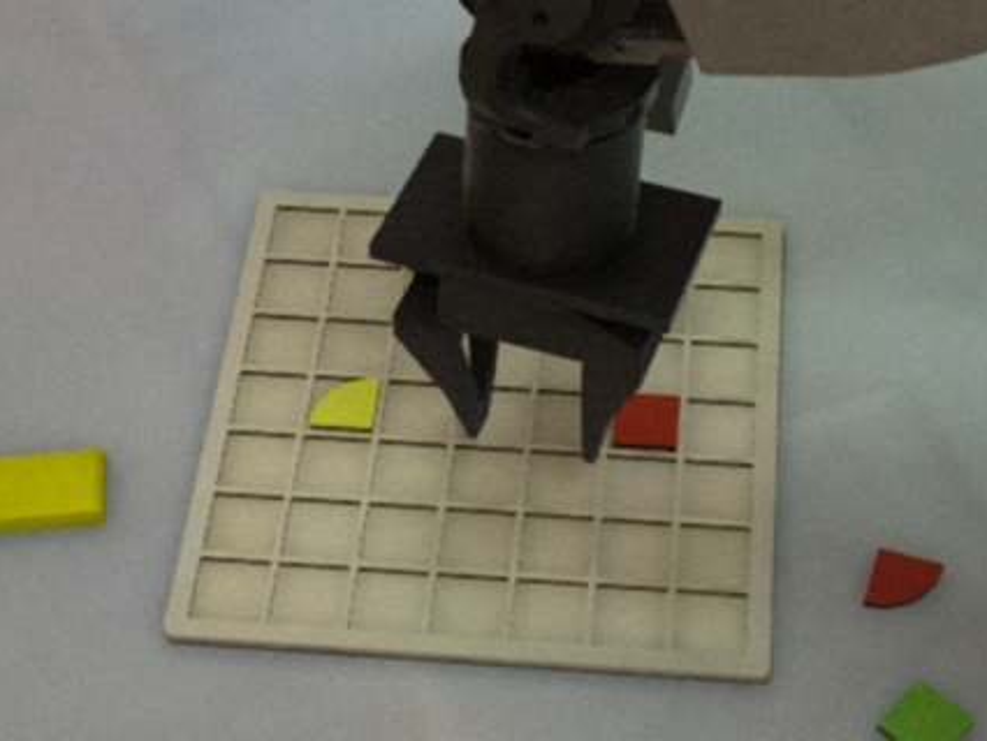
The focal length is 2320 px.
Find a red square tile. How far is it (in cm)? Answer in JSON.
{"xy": [654, 411], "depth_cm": 90.0}
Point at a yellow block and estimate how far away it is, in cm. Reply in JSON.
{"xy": [17, 505], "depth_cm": 87.0}
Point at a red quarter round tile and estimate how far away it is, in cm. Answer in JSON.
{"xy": [890, 591], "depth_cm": 85.0}
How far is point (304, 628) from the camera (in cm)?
84.0
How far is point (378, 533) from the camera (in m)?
0.869
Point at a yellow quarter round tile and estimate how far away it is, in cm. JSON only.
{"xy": [351, 399], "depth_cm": 90.4}
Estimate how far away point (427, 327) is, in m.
0.769
